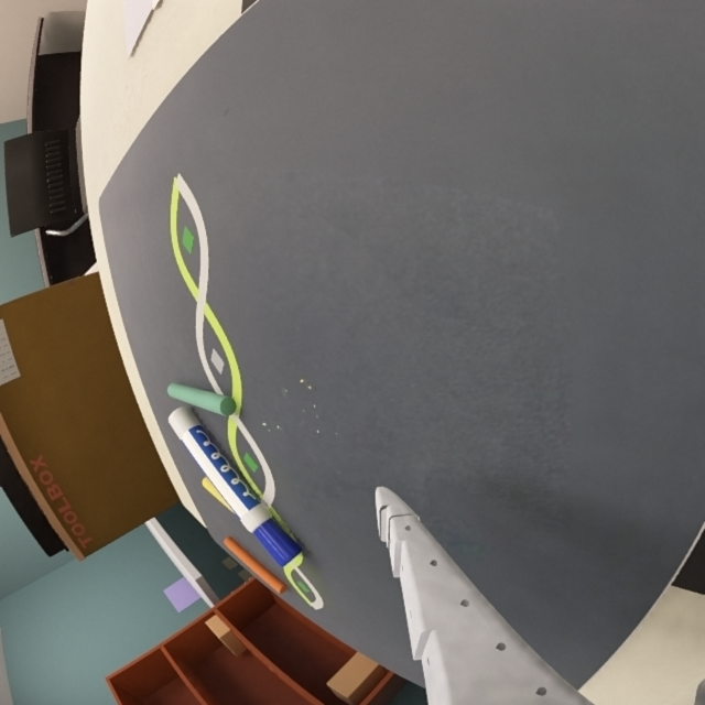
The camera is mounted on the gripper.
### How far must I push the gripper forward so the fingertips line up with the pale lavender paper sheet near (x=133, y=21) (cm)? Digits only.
15.0

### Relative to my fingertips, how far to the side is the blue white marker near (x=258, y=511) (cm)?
left 4.0

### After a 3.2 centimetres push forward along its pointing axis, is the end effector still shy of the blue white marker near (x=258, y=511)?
yes

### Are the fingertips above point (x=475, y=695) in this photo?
yes

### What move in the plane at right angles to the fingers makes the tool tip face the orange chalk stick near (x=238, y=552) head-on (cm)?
left 8.6, then down 21.2

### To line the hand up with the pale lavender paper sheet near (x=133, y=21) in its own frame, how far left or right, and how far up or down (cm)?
left 12.5, then up 20.7

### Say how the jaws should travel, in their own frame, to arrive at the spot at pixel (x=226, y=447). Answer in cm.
left 6.1, then down 7.1, then forward 10.2

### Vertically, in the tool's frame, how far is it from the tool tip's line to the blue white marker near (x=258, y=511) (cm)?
down 9.5

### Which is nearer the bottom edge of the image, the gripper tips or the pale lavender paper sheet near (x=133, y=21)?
the gripper tips

